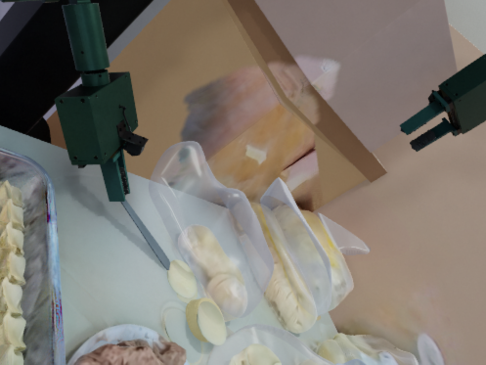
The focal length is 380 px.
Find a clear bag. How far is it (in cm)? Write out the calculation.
Location: (191, 220)
Opposite edges: (171, 146), (255, 307)
Span in the image = √((255 - 171)² + (307 - 146)²) = 182 px
Physical span ≈ 34.4 cm
Depth = focal length × physical span / span in the image = 380 × 34.4 / 182 = 71.8 cm
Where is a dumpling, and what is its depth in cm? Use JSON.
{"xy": [4, 188], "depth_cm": 45.1}
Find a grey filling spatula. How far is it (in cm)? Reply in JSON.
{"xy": [136, 218], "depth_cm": 60.4}
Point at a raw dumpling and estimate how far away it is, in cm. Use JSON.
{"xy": [3, 333], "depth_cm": 35.3}
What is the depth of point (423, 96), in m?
0.82
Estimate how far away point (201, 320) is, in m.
0.59
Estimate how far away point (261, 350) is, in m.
0.63
